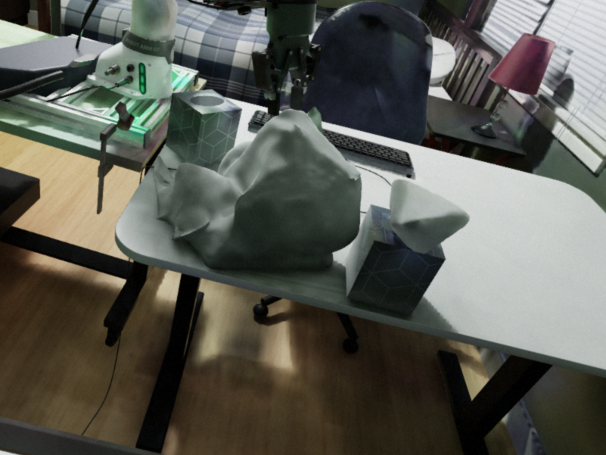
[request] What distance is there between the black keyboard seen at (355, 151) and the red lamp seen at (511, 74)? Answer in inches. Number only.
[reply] 33.0
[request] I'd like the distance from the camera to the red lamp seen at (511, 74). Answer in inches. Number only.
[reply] 65.5
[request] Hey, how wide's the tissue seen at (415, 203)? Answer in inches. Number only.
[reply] 4.4
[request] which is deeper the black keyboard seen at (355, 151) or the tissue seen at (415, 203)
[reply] black keyboard
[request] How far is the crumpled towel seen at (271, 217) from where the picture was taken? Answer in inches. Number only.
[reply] 30.5
